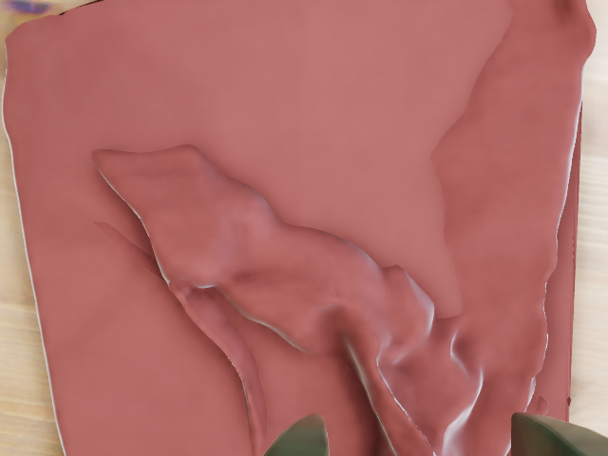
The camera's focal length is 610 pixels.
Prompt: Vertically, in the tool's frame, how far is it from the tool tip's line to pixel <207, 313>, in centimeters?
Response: up by 1.0 cm

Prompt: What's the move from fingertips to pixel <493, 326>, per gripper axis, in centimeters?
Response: right by 5.8 cm, up by 0.2 cm, forward by 12.1 cm

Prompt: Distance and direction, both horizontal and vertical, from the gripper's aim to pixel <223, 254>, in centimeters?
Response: left by 5.8 cm, up by 3.7 cm

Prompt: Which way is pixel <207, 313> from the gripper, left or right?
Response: left

